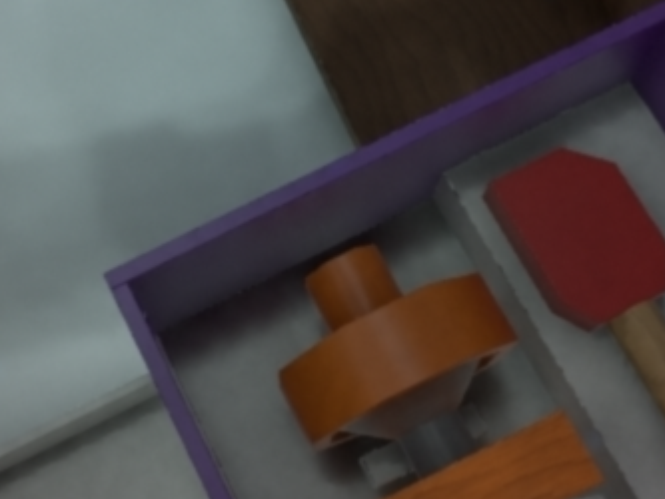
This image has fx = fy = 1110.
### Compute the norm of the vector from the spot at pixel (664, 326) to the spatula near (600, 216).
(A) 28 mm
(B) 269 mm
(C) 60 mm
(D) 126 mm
A

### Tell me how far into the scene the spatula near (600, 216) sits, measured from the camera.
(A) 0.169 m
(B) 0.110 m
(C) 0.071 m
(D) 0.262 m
D

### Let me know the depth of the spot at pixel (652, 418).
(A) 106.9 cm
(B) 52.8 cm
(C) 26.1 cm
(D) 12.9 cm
C

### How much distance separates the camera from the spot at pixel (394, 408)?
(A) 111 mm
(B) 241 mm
B

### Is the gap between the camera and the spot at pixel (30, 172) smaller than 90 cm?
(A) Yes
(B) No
A

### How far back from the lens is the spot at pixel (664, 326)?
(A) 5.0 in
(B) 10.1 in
B

